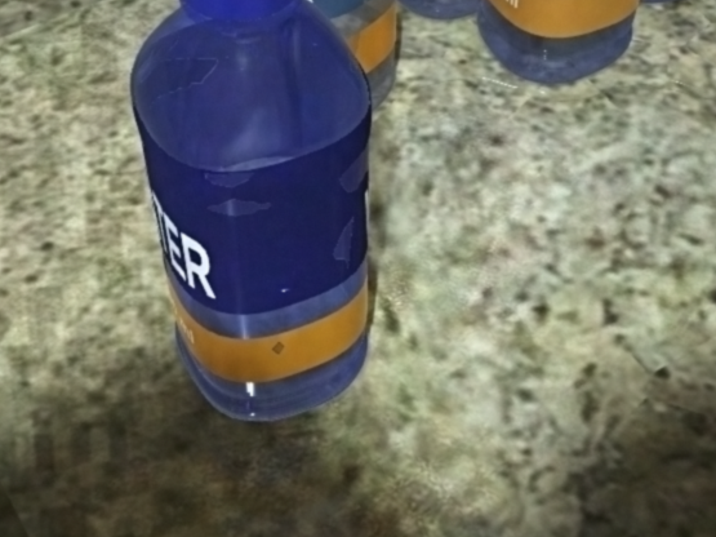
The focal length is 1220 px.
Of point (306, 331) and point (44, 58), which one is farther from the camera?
point (44, 58)
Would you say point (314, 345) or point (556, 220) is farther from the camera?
point (556, 220)
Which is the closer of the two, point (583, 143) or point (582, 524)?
point (582, 524)
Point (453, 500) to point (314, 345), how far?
approx. 6.8 centimeters
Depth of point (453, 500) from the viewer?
approx. 39.3 centimeters
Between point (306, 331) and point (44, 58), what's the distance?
approx. 22.9 centimeters
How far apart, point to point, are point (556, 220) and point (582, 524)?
approx. 12.9 centimeters
